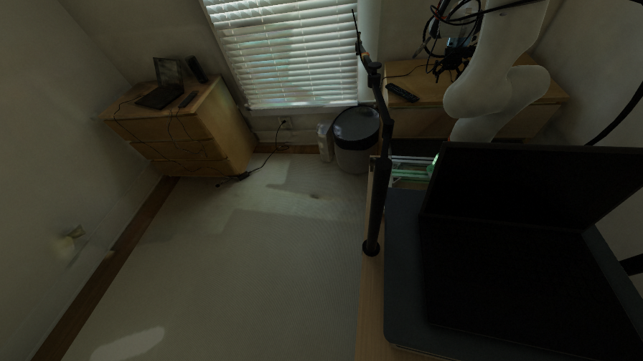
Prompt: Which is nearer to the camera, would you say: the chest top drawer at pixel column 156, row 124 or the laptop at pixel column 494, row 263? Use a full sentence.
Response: Checking the chest top drawer at pixel column 156, row 124 against the laptop at pixel column 494, row 263, the one with less depth is the laptop.

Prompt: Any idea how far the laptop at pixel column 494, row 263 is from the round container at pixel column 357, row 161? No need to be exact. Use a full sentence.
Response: The distance of the laptop at pixel column 494, row 263 from the round container at pixel column 357, row 161 is about 1.2 m.

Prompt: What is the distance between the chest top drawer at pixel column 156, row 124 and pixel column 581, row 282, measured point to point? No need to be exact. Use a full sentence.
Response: Going straight from the chest top drawer at pixel column 156, row 124 to pixel column 581, row 282 covers 2.1 m.

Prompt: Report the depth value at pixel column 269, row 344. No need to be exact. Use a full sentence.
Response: Pixel column 269, row 344 appears at a camera distance of 1.2 m.

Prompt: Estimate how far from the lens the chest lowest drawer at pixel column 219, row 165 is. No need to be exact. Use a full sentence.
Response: The chest lowest drawer at pixel column 219, row 165 lies at roughly 1.8 m from the camera.

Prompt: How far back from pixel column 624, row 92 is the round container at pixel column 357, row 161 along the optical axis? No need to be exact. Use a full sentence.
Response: Measured from the camera, the round container at pixel column 357, row 161 sits behind pixel column 624, row 92 by 0.8 m.

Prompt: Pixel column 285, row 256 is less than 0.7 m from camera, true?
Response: Nope.

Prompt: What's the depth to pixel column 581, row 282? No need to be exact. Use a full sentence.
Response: The camera's distance to pixel column 581, row 282 comes out to 0.5 m.

